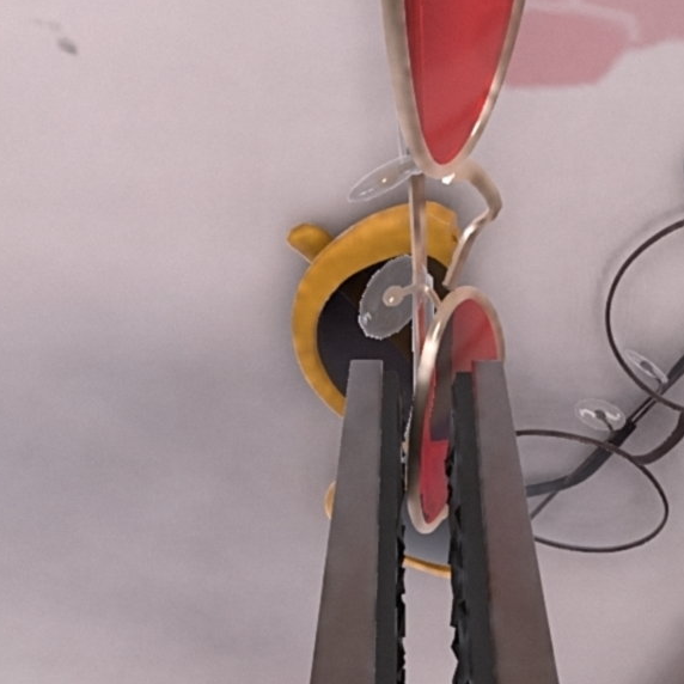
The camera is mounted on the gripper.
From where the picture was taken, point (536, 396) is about 0.219 metres away.
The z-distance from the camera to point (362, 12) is 0.153 metres.
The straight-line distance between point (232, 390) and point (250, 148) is 0.079 metres.
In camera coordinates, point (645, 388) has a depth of 0.191 metres.
